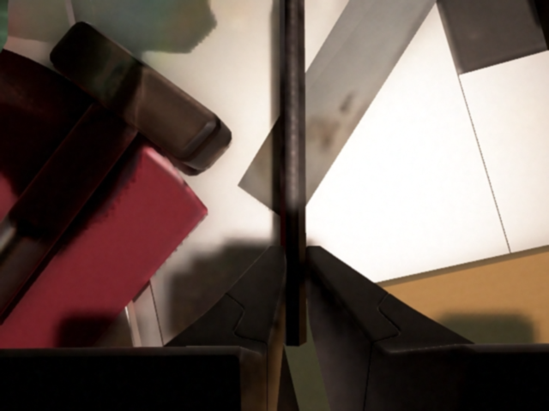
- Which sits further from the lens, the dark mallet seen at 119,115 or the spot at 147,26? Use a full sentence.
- Looking at the spot at 147,26 and the dark mallet seen at 119,115, the one further back is the spot at 147,26.
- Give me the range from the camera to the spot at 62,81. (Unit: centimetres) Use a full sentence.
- From the viewpoint of this photo, the spot at 62,81 is 18.5 cm away.
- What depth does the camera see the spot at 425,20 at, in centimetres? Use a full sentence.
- The distance between the lens and the spot at 425,20 is 17.5 cm.
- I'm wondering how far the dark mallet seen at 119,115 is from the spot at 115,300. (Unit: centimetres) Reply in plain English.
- Straight-line distance, the spot at 115,300 to the dark mallet seen at 119,115: 8.6 cm.
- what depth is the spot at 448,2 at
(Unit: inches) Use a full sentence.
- The spot at 448,2 has a depth from the camera of 6.9 in.
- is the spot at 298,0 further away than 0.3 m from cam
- no
